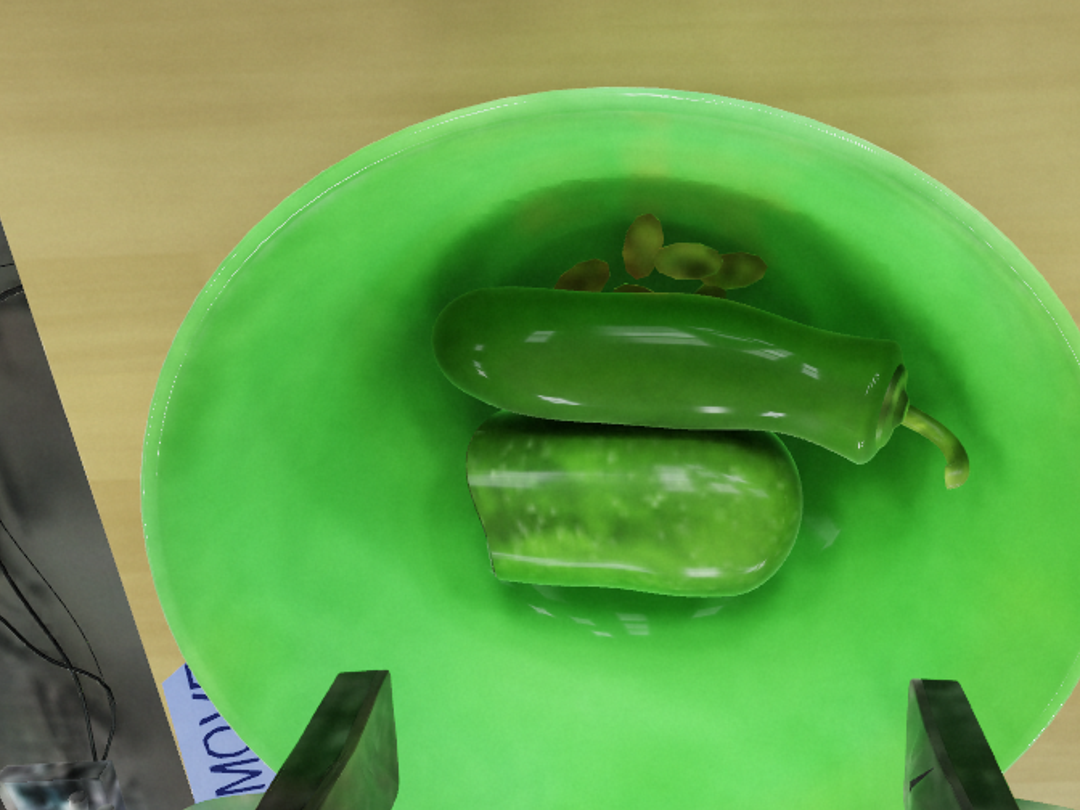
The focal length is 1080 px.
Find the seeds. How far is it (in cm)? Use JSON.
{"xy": [709, 265], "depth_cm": 21.9}
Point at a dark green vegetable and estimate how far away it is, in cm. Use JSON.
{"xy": [730, 352], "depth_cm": 19.9}
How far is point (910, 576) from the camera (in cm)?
22.3
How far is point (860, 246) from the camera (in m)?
0.196
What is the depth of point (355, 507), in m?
0.220
